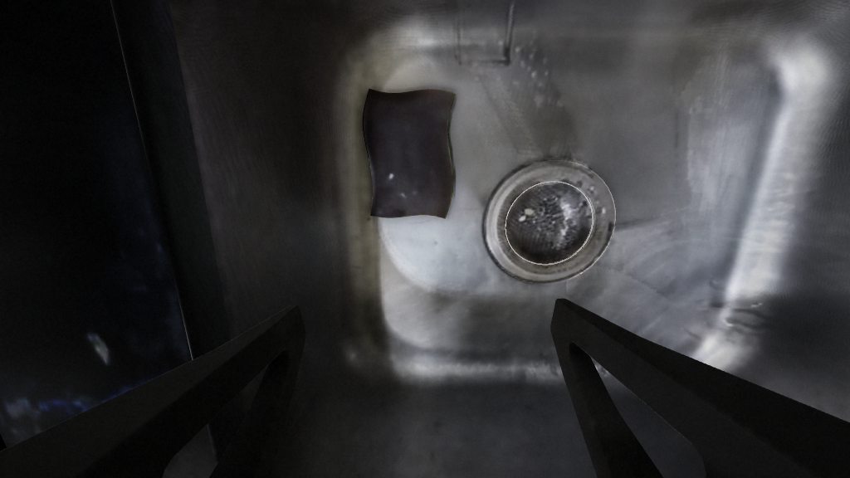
The steel drain strainer measures 11.8cm across.
Measured along its longest side, the dark scouring sponge is about 10.3cm.
The real width of the dark scouring sponge is roughly 7.1cm.
